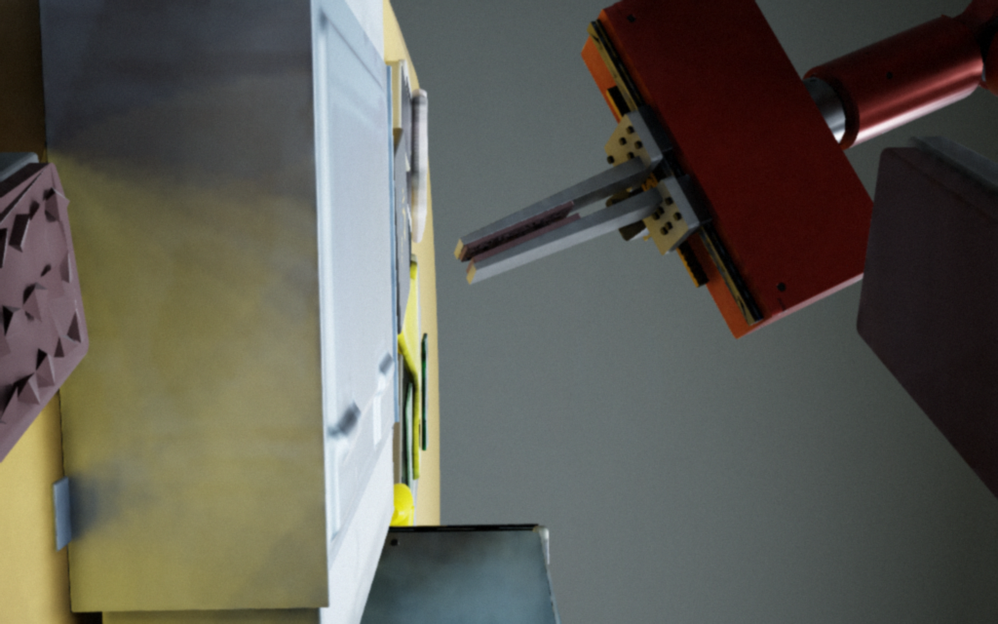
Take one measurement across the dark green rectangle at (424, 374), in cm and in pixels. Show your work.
True size ≈ 10.2 cm
Opposite edges: (424, 333), (425, 450)
Apparent size = √((425 - 424)² + (450 - 333)²) = 117 px
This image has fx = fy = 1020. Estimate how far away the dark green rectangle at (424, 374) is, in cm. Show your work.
Distance = focal length · true size / apparent size = 1020 · 10.2 / 117 = 88.9 cm
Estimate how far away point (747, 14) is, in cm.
48.8
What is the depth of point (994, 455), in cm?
7.7
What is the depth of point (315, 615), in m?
0.19
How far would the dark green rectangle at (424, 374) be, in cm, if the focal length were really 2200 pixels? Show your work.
Distance = focal length · true size / apparent size = 2200 · 10.2 / 117 = 191.8 cm
